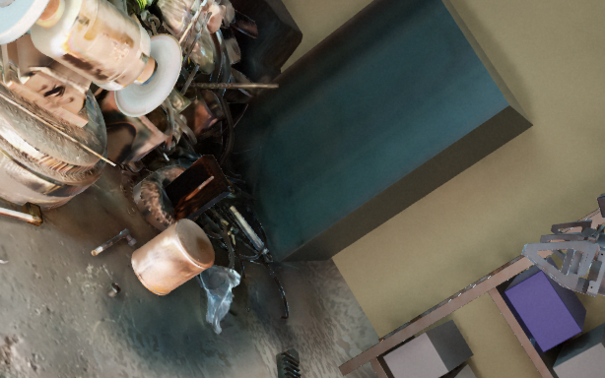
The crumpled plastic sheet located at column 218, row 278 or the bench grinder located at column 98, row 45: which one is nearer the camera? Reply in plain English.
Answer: In the depth comparison of the crumpled plastic sheet located at column 218, row 278 and the bench grinder located at column 98, row 45, the closer one is the bench grinder.
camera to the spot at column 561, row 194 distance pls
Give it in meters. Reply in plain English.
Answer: Relative to the camera, the spot at column 561, row 194 sits at a depth of 2.49 m.
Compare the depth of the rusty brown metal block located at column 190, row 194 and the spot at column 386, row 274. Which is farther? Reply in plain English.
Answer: Between the rusty brown metal block located at column 190, row 194 and the spot at column 386, row 274, the object deeper in the scene is the spot at column 386, row 274.
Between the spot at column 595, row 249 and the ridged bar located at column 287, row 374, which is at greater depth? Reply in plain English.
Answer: Ranking the spot at column 595, row 249 and the ridged bar located at column 287, row 374 by depth, the farther comes out as the ridged bar located at column 287, row 374.
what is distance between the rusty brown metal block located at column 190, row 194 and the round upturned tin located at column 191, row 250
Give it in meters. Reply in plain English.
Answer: The vector from the rusty brown metal block located at column 190, row 194 to the round upturned tin located at column 191, row 250 has a length of 0.23 m.
